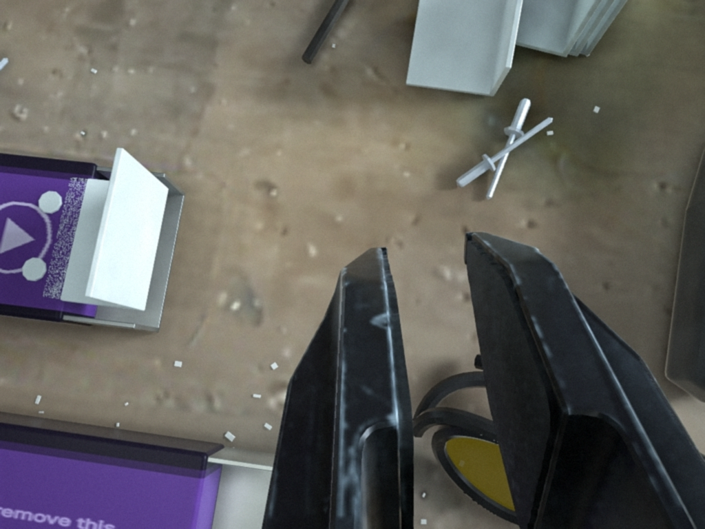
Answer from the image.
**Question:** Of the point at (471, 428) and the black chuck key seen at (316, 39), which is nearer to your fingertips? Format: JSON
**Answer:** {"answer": "point at (471, 428)"}

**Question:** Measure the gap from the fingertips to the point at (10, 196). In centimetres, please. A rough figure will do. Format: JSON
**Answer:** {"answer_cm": 15}

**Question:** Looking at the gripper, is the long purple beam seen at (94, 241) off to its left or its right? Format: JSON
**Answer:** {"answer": "left"}

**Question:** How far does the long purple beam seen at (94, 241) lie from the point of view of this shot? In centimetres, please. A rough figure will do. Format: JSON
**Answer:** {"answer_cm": 17}

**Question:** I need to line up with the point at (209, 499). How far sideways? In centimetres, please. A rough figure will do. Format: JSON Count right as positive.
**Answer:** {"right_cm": -6}

